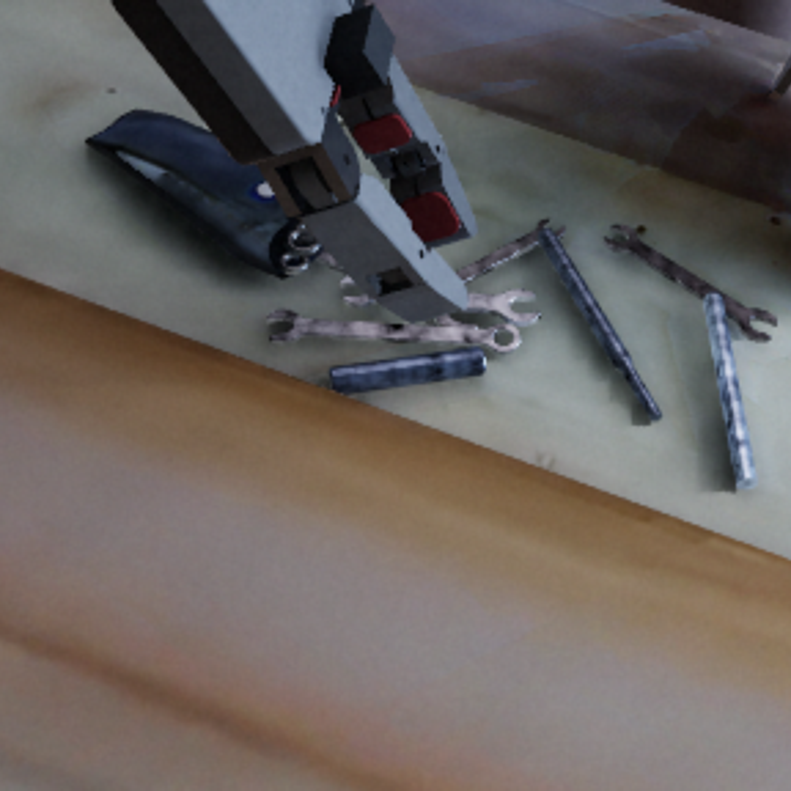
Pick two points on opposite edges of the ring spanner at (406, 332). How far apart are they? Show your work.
True size ≈ 13.5 cm
Endpoints: (291, 328), (518, 337)
Size in the image = √((518 - 291)² + (337 - 328)²) = 227 px
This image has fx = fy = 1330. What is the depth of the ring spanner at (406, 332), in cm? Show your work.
Distance from the camera = focal length × true size / size in the image = 1330 × 13.5 / 227 = 79.1 cm
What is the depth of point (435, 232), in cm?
79.0
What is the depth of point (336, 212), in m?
0.669
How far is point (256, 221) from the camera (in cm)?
81.0
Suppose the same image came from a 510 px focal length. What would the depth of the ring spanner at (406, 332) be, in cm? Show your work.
Distance from the camera = focal length × true size / size in the image = 510 × 13.5 / 227 = 30.3 cm
